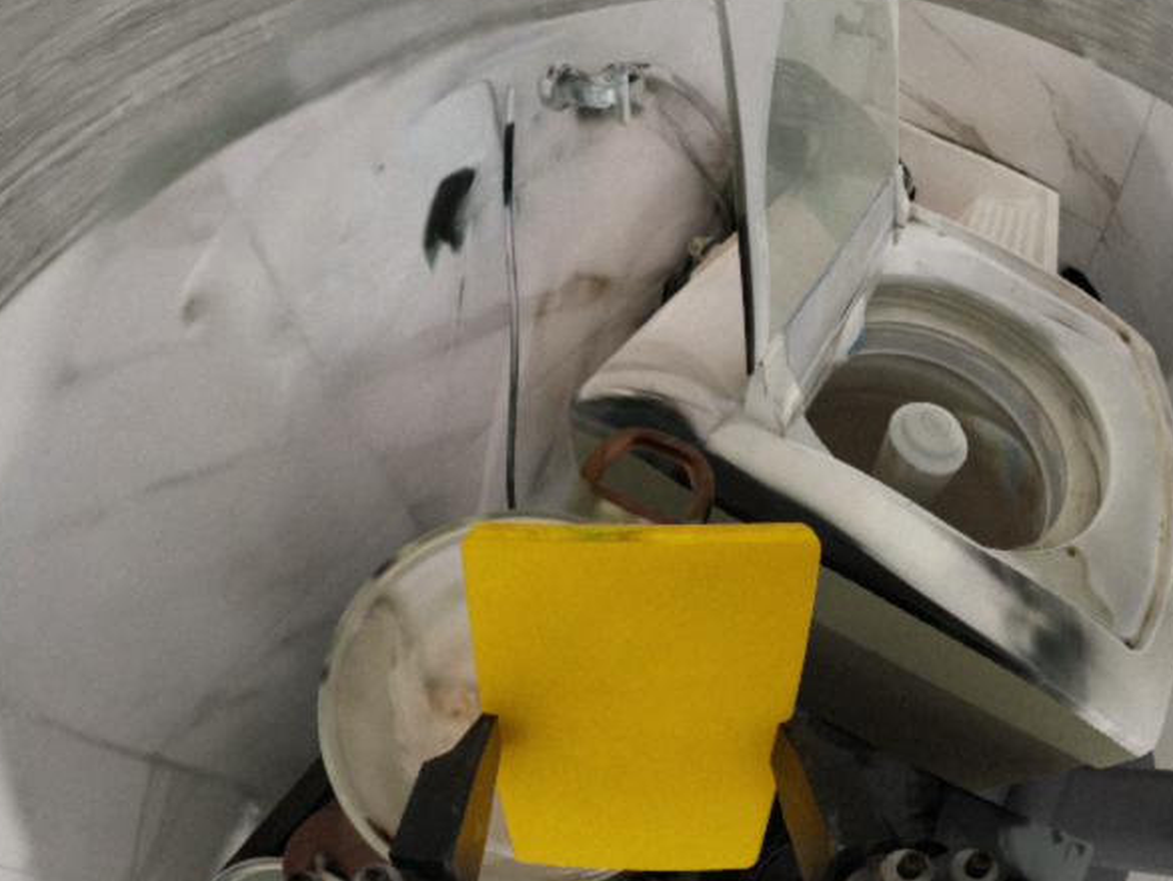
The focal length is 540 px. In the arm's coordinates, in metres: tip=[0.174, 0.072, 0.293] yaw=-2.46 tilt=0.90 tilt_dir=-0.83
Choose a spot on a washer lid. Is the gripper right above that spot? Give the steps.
Washer lid: at (811, 9)
Spot straight below the gripper: (645, 763)
Gap right in the image ≈ 0.126 m
Gap up in the image ≈ 0.329 m
Image right, in the arm's axes = (cos(yaw), sin(yaw)) = (cos(-2.46), sin(-2.46)) = (-0.777, -0.630)
Image up, in the arm's axes = (-sin(yaw), cos(yaw)) = (0.630, -0.777)
Move = gap right × image right + gap up × image up = 0.126 × (-0.777, -0.630) + 0.329 × (0.630, -0.777) = (0.109, -0.335) m
New position = tip + move = (0.174, 0.072) + (0.109, -0.335) = (0.283, -0.263) m
Distance to move = √(0.109² + (-0.335)²) = 0.352 m
Lined up (within 0.02 m)? 0.352 ≥ 0.02, so no
